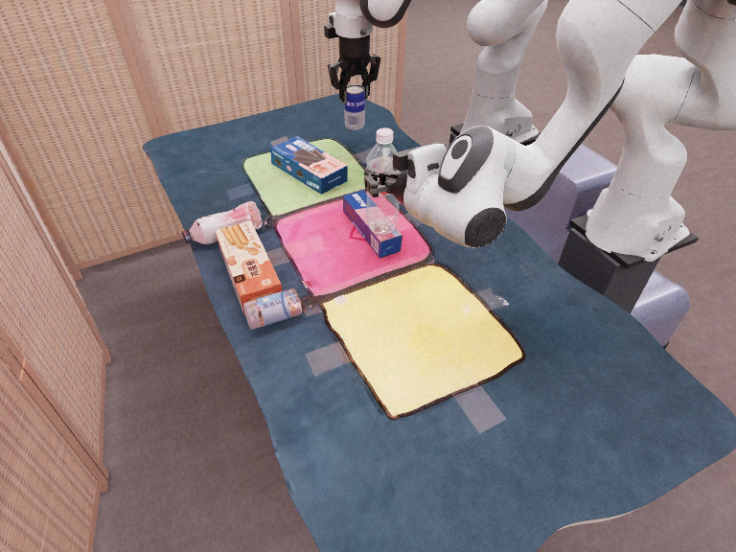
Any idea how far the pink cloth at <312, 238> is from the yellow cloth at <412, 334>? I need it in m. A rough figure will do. 0.4
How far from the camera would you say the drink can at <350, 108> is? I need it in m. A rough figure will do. 1.4
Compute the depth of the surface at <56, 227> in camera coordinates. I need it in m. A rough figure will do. 1.9
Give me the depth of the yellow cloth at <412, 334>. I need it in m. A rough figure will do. 1.0
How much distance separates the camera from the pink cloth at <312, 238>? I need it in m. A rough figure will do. 1.2
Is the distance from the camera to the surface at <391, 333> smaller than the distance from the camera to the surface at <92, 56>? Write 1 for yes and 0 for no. 1
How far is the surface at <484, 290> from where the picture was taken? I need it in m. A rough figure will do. 1.1
